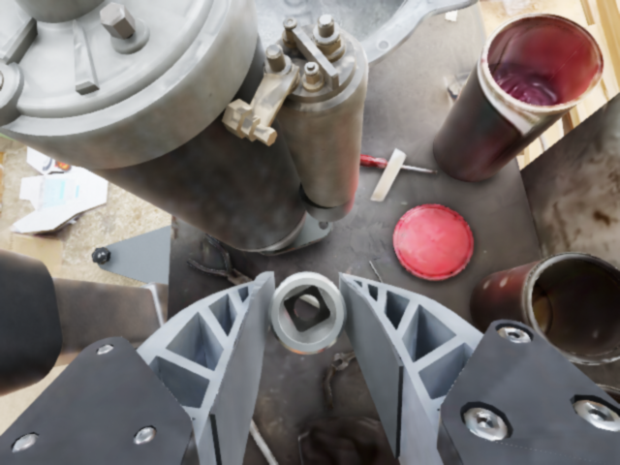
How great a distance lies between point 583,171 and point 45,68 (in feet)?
1.555

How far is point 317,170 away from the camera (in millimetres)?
233

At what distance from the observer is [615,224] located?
0.338 m

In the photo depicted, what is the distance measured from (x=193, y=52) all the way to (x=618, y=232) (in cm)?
41.8

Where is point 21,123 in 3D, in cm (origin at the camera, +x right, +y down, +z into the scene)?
(-11.2, -4.2, 13.0)

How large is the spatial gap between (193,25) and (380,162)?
1.320 feet

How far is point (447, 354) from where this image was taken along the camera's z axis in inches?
2.58

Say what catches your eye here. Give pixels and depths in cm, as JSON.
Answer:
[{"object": "dark pliers", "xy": [231, 273], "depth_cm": 48.9}, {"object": "red lid", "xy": [440, 232], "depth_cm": 47.5}, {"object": "flat beige strip", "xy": [391, 170], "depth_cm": 50.0}, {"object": "silver socket", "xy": [279, 309], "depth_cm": 10.2}]

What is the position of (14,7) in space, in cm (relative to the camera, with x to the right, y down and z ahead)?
(-12.2, -9.3, 13.7)

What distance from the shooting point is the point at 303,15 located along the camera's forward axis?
0.505 meters

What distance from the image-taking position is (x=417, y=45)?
558 millimetres

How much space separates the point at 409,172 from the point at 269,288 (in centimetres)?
44.2

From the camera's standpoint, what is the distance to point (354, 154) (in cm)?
23.0

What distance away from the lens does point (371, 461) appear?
40.0cm

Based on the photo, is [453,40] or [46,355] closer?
[46,355]

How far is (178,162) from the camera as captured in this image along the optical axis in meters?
0.165

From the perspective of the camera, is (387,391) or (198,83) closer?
(387,391)

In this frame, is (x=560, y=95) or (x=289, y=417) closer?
(x=560, y=95)
